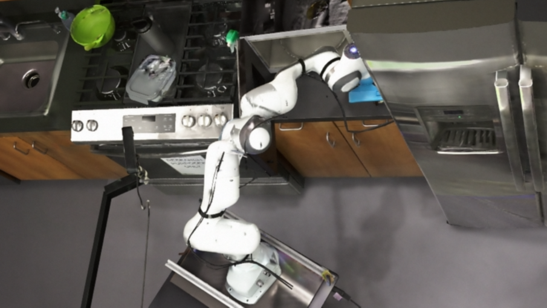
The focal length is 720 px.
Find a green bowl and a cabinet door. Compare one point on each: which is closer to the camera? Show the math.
Green bowl: pixel (88, 28), depth ~ 318.3 cm
Cabinet door: pixel (19, 154), depth ~ 364.6 cm
Depths: 318.3 < 364.6
Closer to the camera: green bowl
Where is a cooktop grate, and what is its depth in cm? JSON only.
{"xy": [77, 96], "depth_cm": 308.4}
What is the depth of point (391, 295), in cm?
327.3
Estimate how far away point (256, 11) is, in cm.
267.1
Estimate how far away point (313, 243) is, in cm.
349.0
